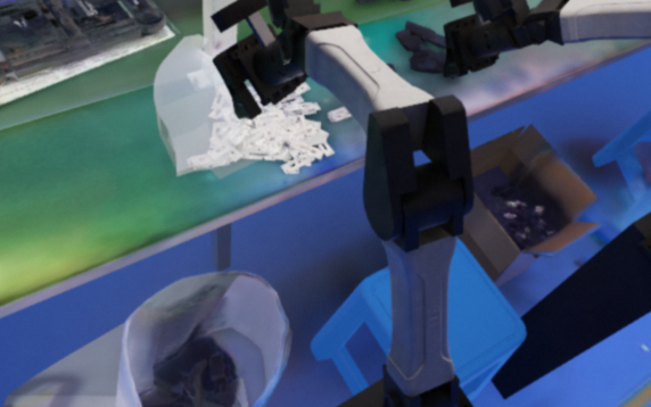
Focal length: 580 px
How far into the scene is the brown cardboard box at pixel (521, 163), counting from the camera?
[A] 168.8 cm
[B] 338.4 cm
-> [A] 168.8 cm
Find out if the dark rectangular assembly at pixel (51, 34) is farther than 240 cm from the camera
[A] No
[B] Yes
-> [A] No
Tell me the distance from the viewpoint to the spot at (562, 193).
[A] 77.8 cm
[B] 160.7 cm
-> [B] 160.7 cm
Give the depth of the spot at (97, 242) relative to the camera.
[A] 50.3 cm
[B] 85.0 cm
[C] 242.7 cm
[D] 143.6 cm
-> [B] 85.0 cm
Along the viewing direction, how far away is the spot at (204, 389)?
[A] 117.7 cm
[B] 241.3 cm
-> [A] 117.7 cm
The spot at (56, 52) and the spot at (562, 172): which of them is farther from the lens?
[A] the spot at (56, 52)
[B] the spot at (562, 172)
-> [B] the spot at (562, 172)
So how far away from us is the spot at (438, 306) in this picture?
[A] 59.7 cm
[B] 118.8 cm
[C] 236.2 cm
[D] 469.7 cm
-> [A] 59.7 cm
